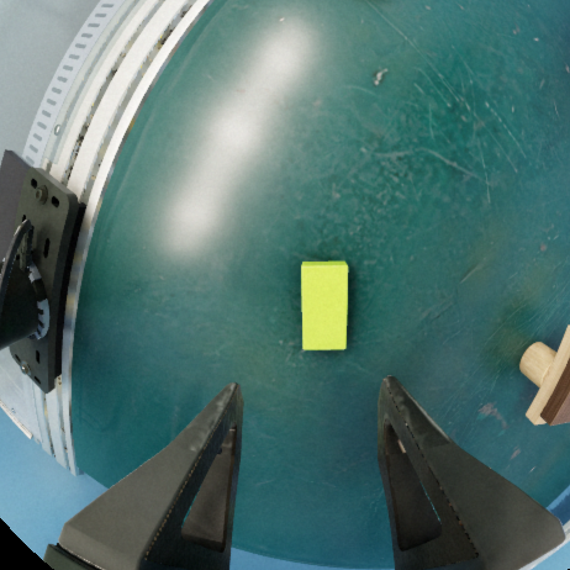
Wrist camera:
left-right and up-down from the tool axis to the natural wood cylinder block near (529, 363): right 6.5 inches and down 2.2 inches
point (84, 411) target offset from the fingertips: left 8.8 inches, down 5.4 inches and forward 1.6 inches
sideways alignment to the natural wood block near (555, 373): right 6.7 inches
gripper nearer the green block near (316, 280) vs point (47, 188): the green block near (316, 280)
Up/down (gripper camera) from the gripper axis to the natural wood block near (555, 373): down
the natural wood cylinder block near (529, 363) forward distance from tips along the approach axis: 1.7 inches
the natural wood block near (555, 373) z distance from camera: 5.1 inches
